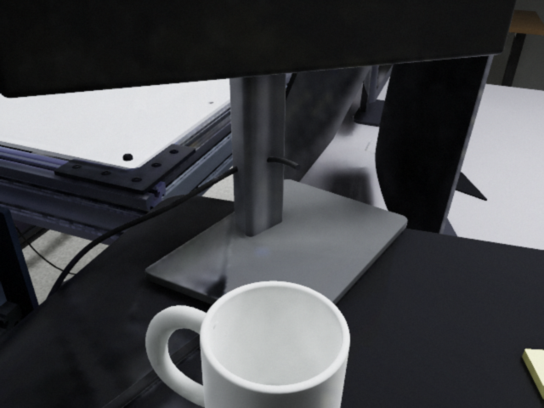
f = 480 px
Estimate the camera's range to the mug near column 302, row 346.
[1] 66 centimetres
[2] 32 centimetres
[2] 32 centimetres
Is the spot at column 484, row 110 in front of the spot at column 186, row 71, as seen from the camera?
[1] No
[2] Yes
[1] No
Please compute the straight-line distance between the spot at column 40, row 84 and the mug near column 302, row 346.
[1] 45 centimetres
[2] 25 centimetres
[2] 25 centimetres
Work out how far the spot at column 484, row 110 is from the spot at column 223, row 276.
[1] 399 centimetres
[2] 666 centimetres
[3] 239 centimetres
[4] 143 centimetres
[4] 143 centimetres
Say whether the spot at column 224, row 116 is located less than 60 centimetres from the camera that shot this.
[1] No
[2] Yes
[1] No
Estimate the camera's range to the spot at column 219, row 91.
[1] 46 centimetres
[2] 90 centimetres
[2] 90 centimetres
